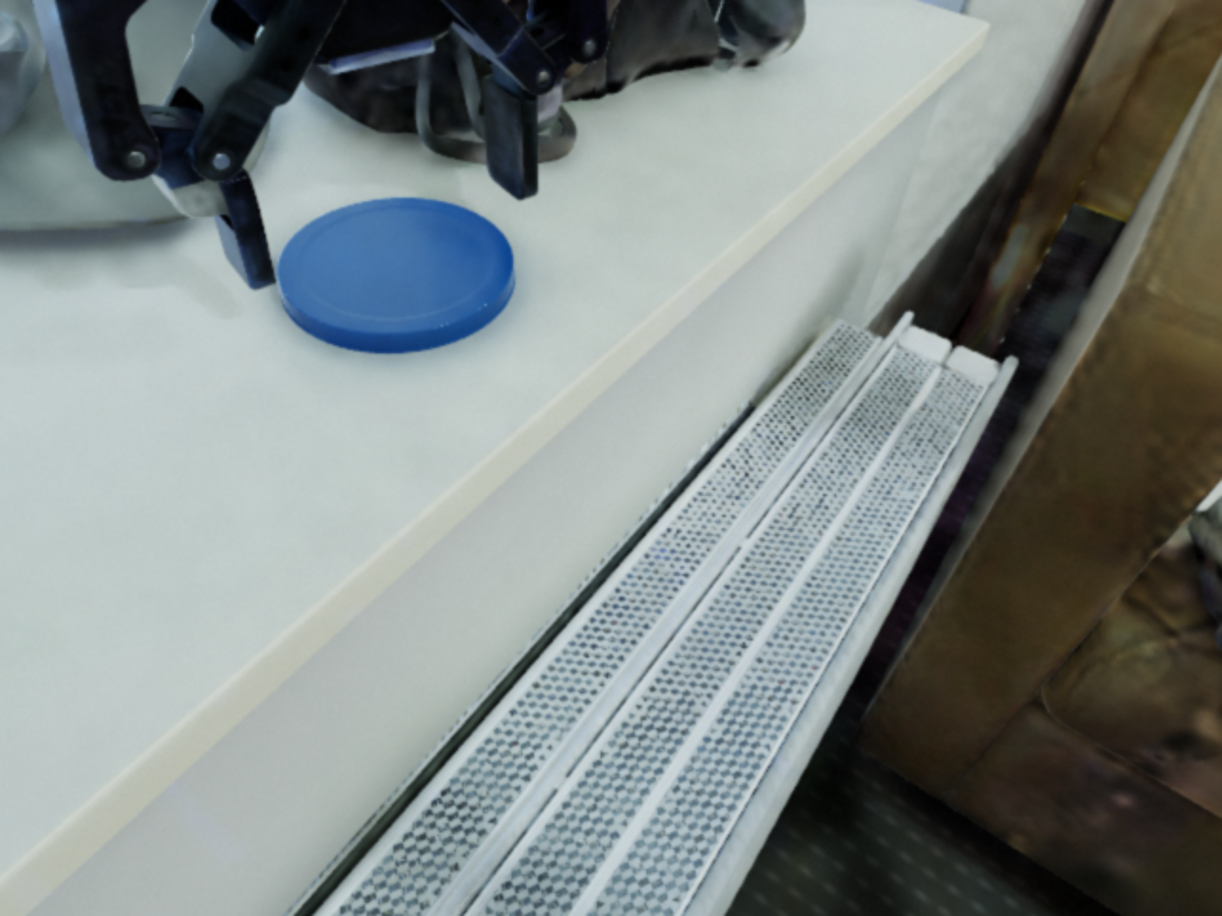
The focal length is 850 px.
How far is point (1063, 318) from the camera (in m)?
1.639
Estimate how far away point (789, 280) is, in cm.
47.8
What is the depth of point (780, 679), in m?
0.387
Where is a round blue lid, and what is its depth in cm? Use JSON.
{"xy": [382, 301], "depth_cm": 27.5}
